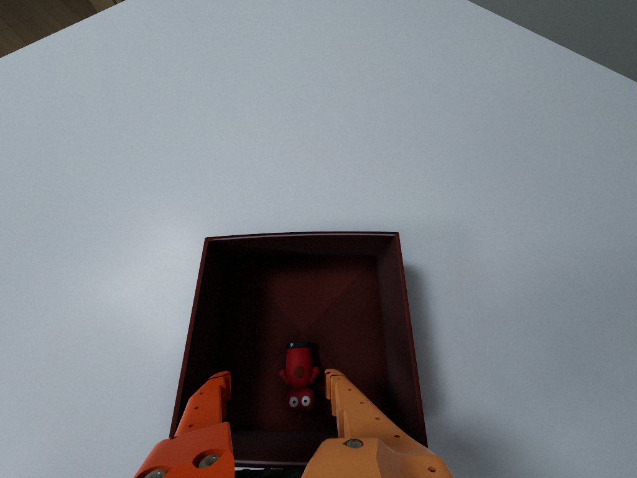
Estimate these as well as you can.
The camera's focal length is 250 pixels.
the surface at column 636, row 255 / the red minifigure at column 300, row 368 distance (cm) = 28
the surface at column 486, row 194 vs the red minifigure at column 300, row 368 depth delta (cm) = 7
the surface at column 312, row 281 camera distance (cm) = 19
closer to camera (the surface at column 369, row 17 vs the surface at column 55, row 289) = surface at column 55, row 289
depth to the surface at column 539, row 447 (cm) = 16
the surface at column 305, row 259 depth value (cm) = 20
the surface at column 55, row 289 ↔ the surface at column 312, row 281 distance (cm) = 19
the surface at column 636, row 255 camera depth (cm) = 20
